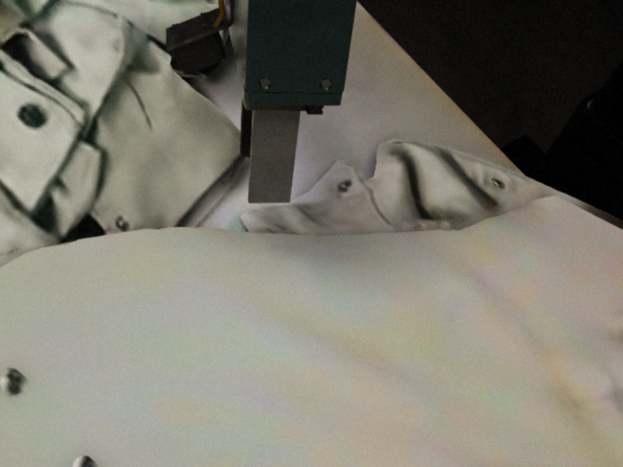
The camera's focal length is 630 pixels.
[request] Is the spot at pixel (x=561, y=224) farther from the camera than the spot at pixel (x=118, y=302), or is it the other way around? Tell me briefly.
[reply] The spot at pixel (x=561, y=224) is more distant.
[request] what depth is the spot at pixel (x=18, y=159) at
Round it. Tell me briefly.
[reply] Roughly 40 centimeters.
[request] how far away is the spot at pixel (x=486, y=320) from the camera in this shot
Round it. Tell me briefly.
[reply] Roughly 39 centimeters.
[request] Between the spot at pixel (x=389, y=253) and the spot at pixel (x=68, y=384), what's closest to the camera? Tell me briefly.
[reply] The spot at pixel (x=68, y=384) is closest.
[request] Give me the range from the camera to the spot at pixel (x=447, y=287). Round it. Tell me briefly.
[reply] Its depth is about 41 centimeters.
